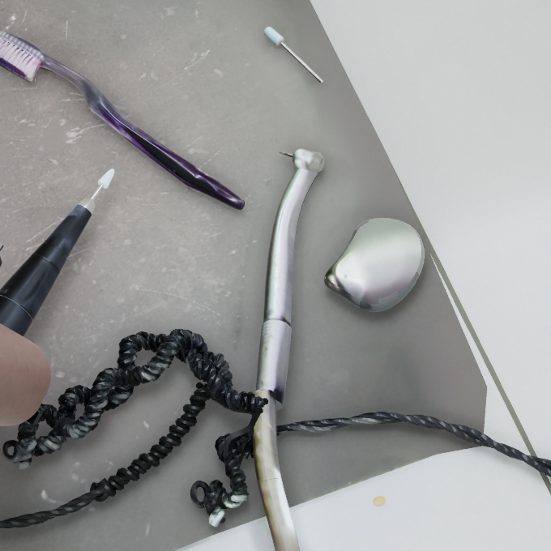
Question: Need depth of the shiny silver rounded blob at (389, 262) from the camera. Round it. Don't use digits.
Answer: One hundred three centimetres.

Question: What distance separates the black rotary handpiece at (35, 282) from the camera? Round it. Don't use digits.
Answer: One hundred two centimetres.

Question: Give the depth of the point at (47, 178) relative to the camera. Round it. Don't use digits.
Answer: One hundred nine centimetres.

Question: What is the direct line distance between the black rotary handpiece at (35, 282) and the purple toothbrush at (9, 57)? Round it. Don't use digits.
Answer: Seventeen centimetres.

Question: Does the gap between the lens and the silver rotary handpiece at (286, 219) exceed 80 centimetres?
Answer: Yes.

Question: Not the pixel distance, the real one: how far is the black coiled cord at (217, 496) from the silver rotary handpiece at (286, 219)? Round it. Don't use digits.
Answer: Seventeen centimetres.

